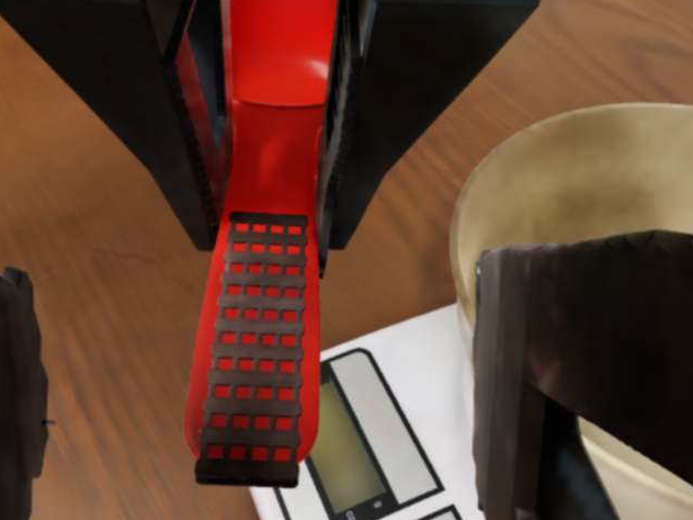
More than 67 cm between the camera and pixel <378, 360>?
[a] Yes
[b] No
[b] No
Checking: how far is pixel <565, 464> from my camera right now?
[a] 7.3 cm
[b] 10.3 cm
[a] 7.3 cm
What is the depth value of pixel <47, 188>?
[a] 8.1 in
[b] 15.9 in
[b] 15.9 in
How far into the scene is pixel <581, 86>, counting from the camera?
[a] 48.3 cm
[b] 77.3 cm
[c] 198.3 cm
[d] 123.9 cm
[a] 48.3 cm
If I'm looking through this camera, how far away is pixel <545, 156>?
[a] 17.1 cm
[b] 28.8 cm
[b] 28.8 cm
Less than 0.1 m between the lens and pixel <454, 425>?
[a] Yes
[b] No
[b] No
